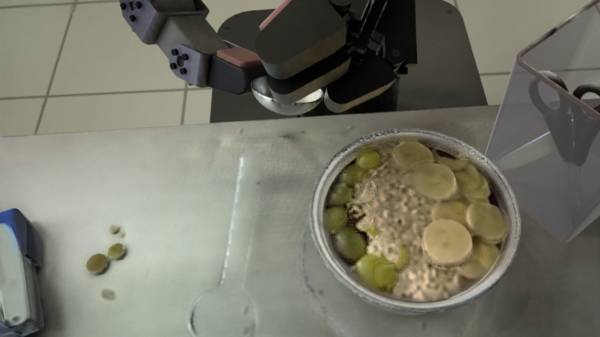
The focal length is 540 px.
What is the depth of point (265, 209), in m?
0.44
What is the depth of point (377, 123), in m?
0.48
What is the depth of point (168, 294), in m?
0.41
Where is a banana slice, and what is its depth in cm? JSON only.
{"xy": [438, 240], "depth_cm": 33.8}
